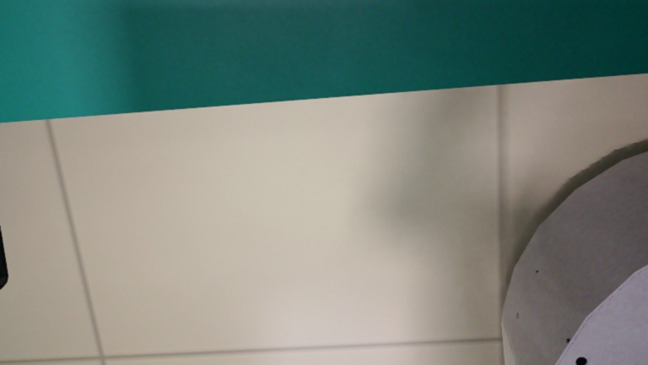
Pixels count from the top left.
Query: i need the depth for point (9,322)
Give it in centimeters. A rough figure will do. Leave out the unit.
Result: 110
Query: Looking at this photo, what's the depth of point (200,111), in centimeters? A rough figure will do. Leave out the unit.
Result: 97
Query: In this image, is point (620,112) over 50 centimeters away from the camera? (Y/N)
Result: Y.
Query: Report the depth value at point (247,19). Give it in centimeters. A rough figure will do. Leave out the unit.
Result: 19
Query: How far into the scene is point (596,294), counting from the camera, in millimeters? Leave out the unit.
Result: 732
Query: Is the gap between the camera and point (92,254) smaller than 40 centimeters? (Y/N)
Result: N.
